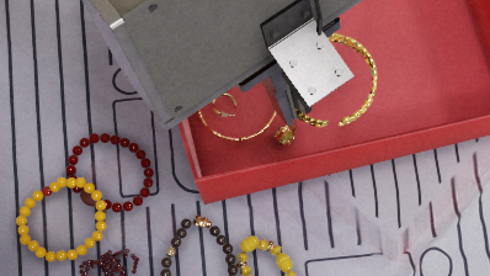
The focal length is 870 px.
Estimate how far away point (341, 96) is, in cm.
66.3
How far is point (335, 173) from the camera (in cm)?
64.9
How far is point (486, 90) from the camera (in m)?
0.665
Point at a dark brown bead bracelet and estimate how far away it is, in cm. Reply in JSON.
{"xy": [198, 219], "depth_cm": 63.0}
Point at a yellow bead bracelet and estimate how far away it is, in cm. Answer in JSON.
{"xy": [33, 248], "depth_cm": 62.3}
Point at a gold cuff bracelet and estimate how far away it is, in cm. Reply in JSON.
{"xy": [368, 59], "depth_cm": 51.9}
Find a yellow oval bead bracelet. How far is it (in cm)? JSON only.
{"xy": [248, 243], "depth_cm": 62.4}
